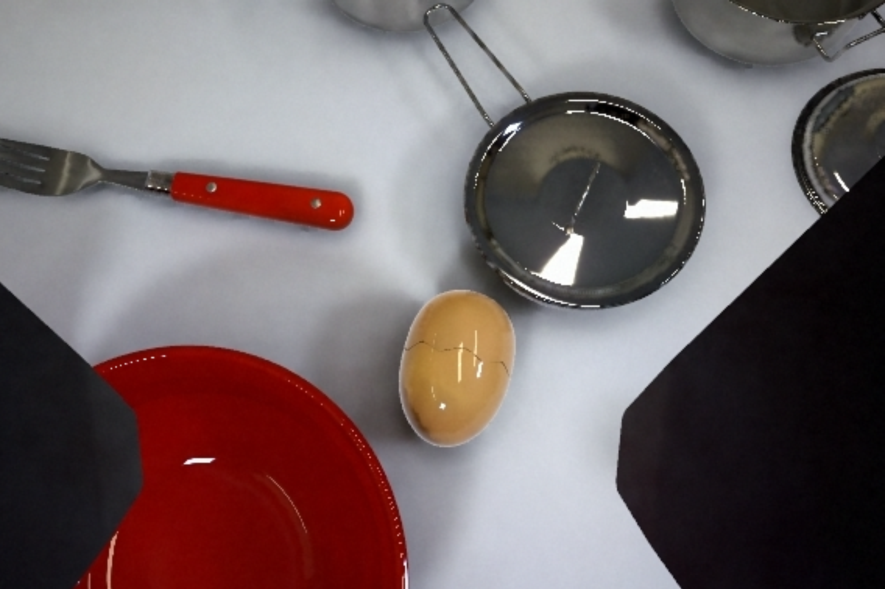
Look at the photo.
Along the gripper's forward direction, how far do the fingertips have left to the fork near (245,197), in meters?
0.240 m from the fingertips.
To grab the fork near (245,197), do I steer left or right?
Easy: left.
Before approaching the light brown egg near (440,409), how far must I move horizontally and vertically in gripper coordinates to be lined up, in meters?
Move 0.021 m right and 0.062 m down.
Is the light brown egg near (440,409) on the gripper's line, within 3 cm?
No.
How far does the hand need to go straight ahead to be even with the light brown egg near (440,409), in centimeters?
That'd be 15.7 cm.
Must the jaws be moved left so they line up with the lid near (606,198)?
No.
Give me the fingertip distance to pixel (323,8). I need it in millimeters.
Something like 325 mm.
